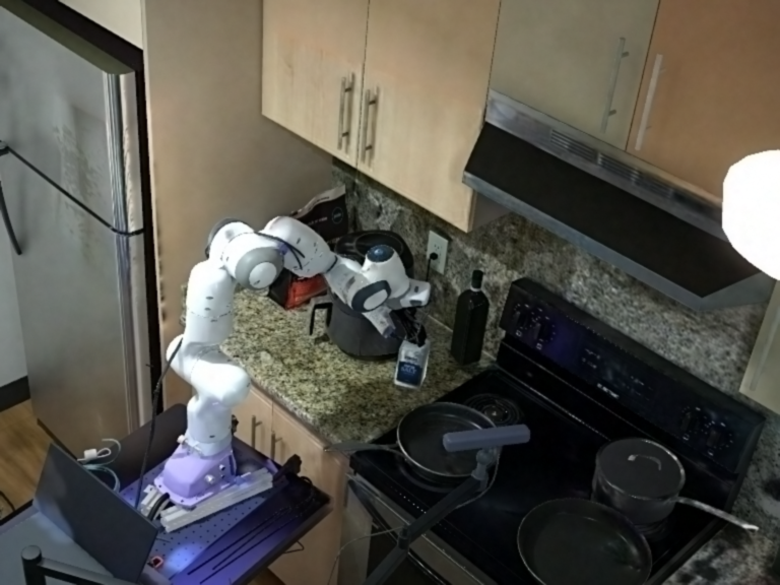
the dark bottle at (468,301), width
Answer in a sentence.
I'd say 0.09 metres.

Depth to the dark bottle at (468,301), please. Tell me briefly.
Close to 3.12 metres.

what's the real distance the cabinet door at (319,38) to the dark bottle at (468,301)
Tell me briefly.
Roughly 0.84 metres.

